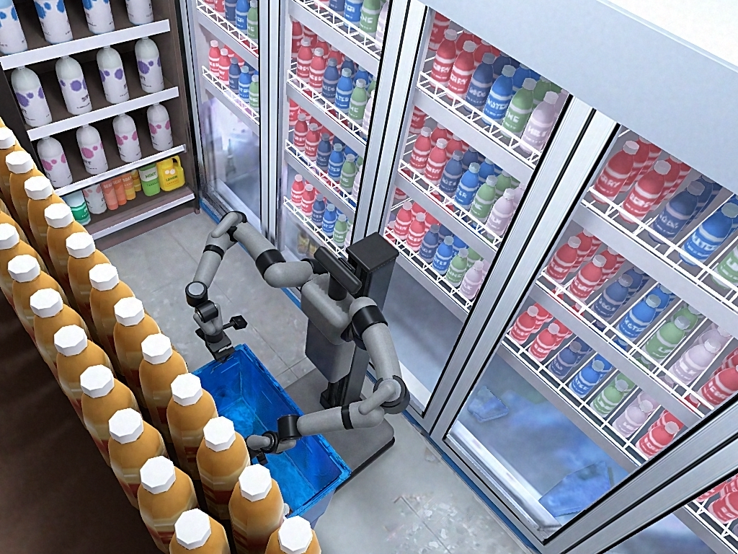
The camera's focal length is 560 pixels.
### Calculate the distance from pixel [290, 505] to pixel [587, 486]. Measure in centimetres. Just the number.
127

### Measure pixel [298, 414] to pixel [203, 409], straight line. Measure in centimetres. Just the number.
120

### depth check: pixel [203, 409] vs pixel [587, 486], which is farther
pixel [587, 486]

